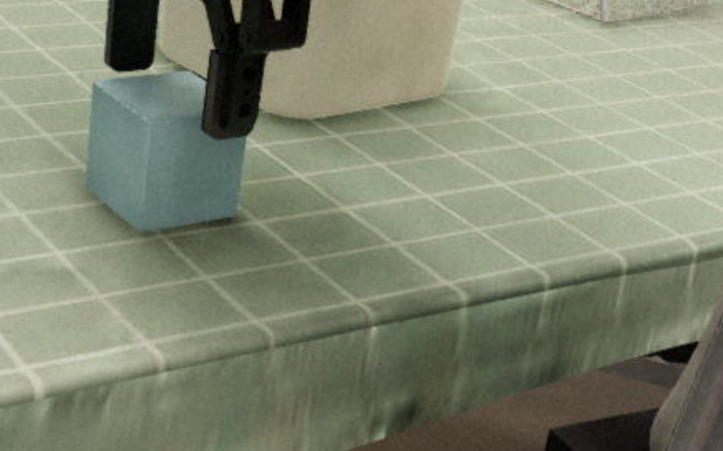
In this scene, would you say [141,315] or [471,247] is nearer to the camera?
[141,315]

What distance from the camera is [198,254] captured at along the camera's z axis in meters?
0.634

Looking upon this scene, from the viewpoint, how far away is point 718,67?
998mm

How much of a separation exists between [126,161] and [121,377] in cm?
13.1

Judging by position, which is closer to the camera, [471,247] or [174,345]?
[174,345]

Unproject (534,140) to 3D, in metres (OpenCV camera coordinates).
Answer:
(0.094, -0.047, 0.820)

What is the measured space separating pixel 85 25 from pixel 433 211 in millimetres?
288

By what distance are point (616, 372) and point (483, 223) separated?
123.0 centimetres

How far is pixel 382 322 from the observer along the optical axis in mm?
612

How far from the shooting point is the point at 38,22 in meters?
0.881

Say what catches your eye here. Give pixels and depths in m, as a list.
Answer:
- light blue cube (150, 160): 0.631 m

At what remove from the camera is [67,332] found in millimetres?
559

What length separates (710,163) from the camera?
2.713 ft

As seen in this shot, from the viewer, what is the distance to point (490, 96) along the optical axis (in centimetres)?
87.6

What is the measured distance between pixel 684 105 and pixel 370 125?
0.220 meters

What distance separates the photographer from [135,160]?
25.10 inches

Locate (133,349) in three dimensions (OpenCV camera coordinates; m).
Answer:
(-0.085, 0.046, 0.555)

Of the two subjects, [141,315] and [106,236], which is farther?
[106,236]
